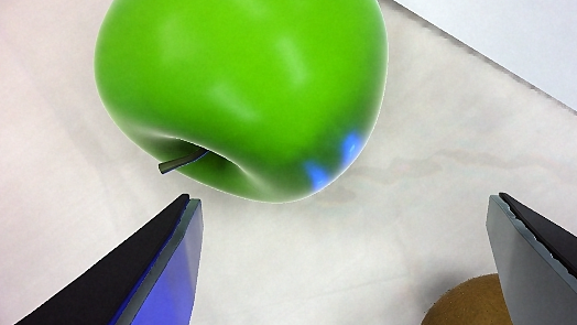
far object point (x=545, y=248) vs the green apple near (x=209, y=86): green apple near (x=209, y=86)
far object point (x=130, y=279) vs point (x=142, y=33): point (x=142, y=33)
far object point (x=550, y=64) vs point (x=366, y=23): point (x=550, y=64)
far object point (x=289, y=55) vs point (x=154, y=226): point (x=289, y=55)
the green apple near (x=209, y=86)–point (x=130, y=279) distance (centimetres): 5.0
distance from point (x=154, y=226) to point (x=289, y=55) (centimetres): 4.7
